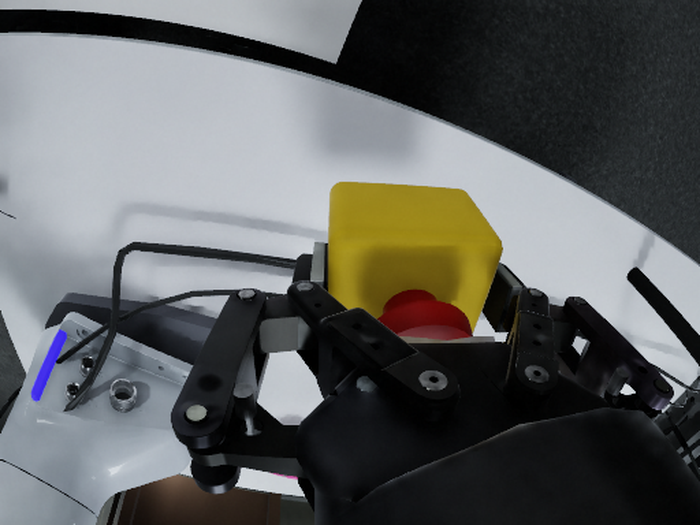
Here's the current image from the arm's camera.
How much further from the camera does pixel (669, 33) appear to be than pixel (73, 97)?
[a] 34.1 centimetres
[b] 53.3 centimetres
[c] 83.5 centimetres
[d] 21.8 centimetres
b
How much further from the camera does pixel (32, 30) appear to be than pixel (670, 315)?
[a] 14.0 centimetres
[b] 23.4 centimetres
b
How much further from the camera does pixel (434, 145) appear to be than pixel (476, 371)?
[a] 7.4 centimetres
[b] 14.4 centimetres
b
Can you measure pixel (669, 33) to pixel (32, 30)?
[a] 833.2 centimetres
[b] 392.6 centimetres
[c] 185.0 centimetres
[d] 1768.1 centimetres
c
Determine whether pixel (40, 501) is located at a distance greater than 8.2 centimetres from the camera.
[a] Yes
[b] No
a
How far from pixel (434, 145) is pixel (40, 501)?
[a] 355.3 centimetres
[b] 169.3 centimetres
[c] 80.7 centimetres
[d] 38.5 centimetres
d
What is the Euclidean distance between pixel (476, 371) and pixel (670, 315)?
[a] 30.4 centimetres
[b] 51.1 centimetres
a
